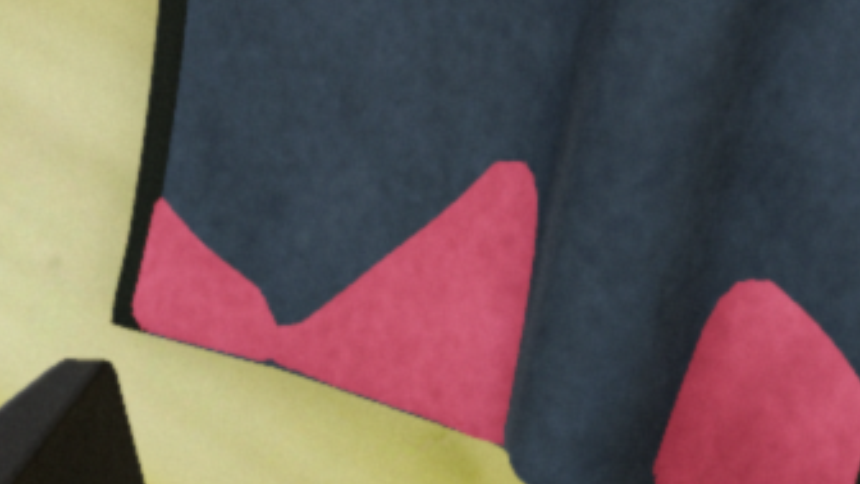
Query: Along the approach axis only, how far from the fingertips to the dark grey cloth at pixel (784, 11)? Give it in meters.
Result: About 0.157 meters
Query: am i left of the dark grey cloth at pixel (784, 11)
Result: Yes
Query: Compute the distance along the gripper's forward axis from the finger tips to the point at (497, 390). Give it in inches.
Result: About 5.1 inches
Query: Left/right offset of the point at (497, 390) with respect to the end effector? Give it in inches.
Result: Left by 0.7 inches
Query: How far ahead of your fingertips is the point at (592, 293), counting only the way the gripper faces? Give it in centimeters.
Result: About 12.5 centimeters
